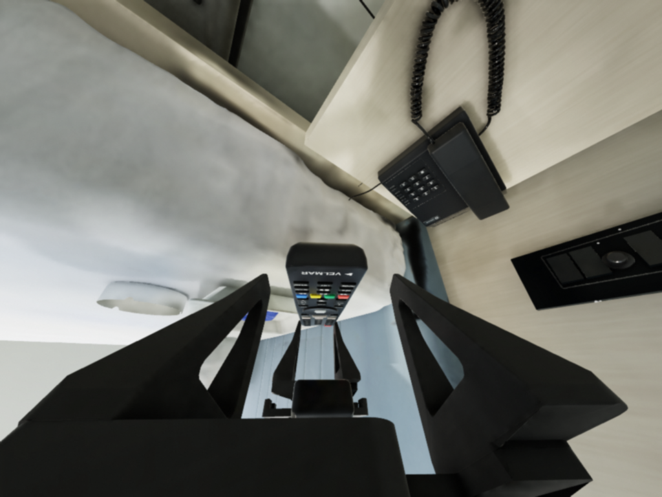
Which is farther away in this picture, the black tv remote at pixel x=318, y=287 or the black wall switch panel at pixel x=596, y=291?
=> The black wall switch panel
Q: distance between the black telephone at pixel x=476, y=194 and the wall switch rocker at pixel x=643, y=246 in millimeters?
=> 190 millimeters
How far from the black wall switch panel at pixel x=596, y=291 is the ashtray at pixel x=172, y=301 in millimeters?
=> 636 millimeters
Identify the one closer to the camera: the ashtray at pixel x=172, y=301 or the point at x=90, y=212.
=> The point at x=90, y=212
